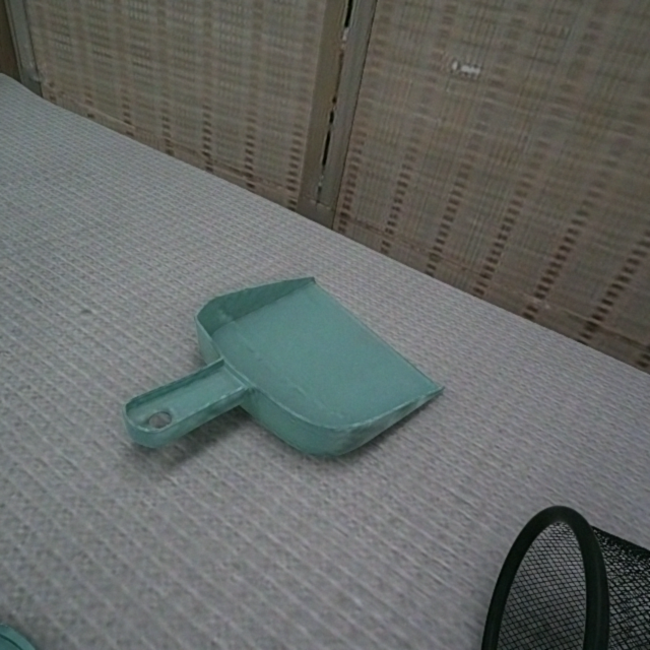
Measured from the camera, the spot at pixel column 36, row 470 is 24 centimetres away.
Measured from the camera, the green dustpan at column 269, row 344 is 33 centimetres away.
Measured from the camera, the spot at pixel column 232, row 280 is 39 centimetres away.
